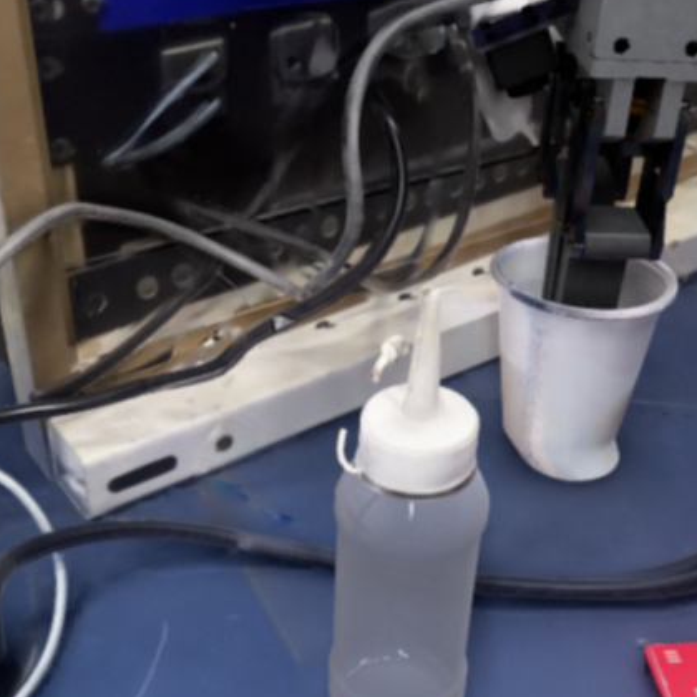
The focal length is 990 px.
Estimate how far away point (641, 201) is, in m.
0.369
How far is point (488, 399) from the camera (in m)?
0.482
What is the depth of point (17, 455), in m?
0.430
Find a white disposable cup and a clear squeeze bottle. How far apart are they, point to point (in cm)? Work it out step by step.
White disposable cup: pixel (546, 382), depth ≈ 40.2 cm
Clear squeeze bottle: pixel (414, 658), depth ≈ 28.6 cm
Gap across the image ≈ 9.5 cm
Depth gap = 40.2 − 28.6 = 11.6 cm
Distance = √(gap across the image² + depth gap²) = √(9.5² + 11.6²) = 15.0 cm
